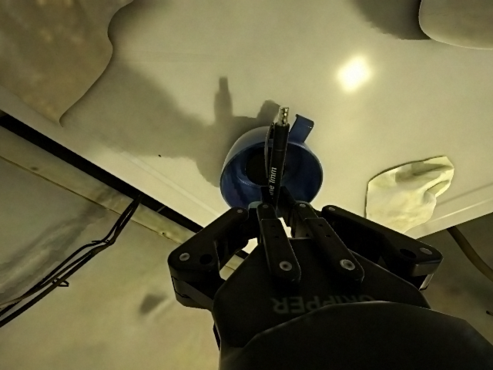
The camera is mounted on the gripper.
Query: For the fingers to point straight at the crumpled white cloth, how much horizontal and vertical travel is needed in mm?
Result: 175 right, then 25 down
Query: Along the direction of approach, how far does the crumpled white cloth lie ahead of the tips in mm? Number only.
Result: 44
